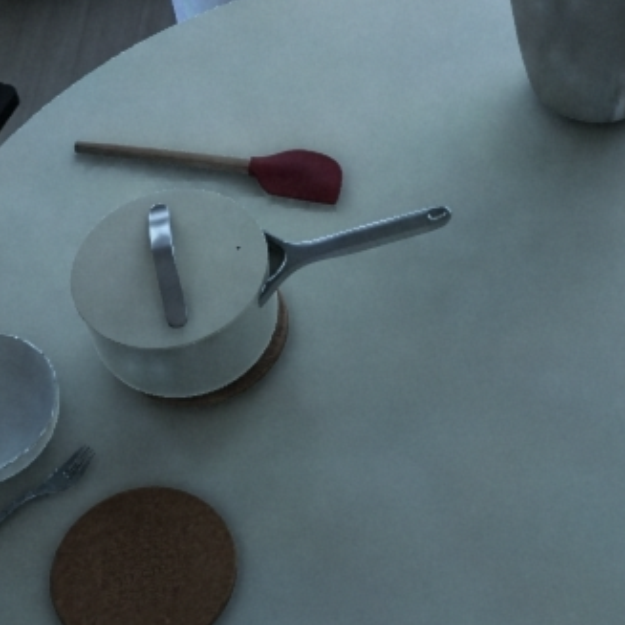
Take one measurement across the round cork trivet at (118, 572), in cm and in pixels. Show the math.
Physical size ≈ 18.6 cm
Edges: (50, 572), (237, 572)
Size in pixels = 237 - 50 = 187 px
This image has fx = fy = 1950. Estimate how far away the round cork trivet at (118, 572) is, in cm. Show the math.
Distance from the camera = focal length × physical size / size in pixels = 1950 × 18.6 / 187 = 194.0 cm
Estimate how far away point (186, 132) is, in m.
2.226
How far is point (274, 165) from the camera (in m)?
2.158
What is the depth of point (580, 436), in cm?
190.4
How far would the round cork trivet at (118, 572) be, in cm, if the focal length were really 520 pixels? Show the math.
Distance from the camera = focal length × physical size / size in pixels = 520 × 18.6 / 187 = 51.7 cm
